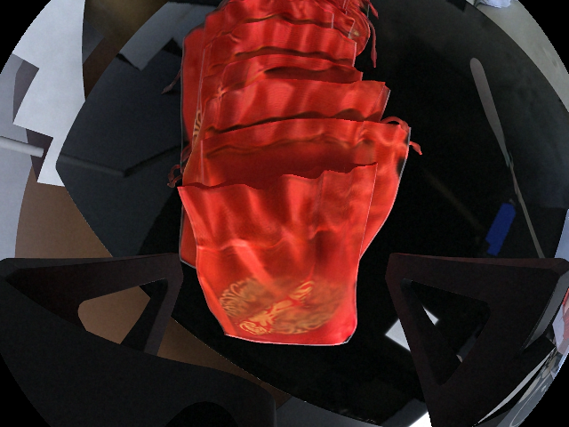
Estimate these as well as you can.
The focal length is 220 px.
farther target (the red drawstring pouch @ (x=266, y=245), the point at (x=237, y=310)) = point at (x=237, y=310)
distance camera to the point at (x=314, y=165) (cm) = 10.1
depth of the point at (x=239, y=334) (cm) = 15.2
range the point at (x=401, y=358) to the point at (x=492, y=138) (cm) = 23.0
